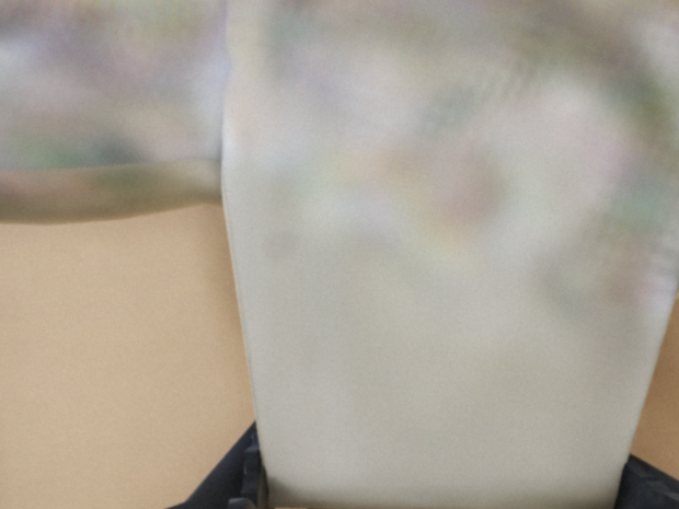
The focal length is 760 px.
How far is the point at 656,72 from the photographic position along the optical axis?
6.9cm

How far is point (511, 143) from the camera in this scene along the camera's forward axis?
0.224 ft

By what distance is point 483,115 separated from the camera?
68mm

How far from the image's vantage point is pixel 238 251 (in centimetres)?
6.8

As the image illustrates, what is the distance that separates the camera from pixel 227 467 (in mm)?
69

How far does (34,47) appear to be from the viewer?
2.64 inches

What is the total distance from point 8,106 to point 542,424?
2.16 inches

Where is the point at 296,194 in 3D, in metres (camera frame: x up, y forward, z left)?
(0.005, 0.067, 0.004)

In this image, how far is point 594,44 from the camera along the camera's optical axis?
0.227 ft

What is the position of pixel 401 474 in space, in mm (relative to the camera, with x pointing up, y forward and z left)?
(-19, 66, -5)

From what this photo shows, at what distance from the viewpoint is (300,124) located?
6.7 cm

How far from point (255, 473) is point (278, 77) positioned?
0.035m

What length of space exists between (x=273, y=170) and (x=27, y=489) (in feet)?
0.272

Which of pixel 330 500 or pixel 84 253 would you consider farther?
pixel 84 253

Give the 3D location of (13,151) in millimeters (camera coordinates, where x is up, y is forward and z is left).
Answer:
(9, 69, 30)

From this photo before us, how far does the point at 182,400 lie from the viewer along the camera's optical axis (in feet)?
0.402

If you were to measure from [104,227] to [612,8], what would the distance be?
0.085 m

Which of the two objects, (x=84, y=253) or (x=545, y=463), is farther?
(x=84, y=253)

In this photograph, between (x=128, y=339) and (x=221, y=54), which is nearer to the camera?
(x=221, y=54)

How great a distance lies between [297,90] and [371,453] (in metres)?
0.033
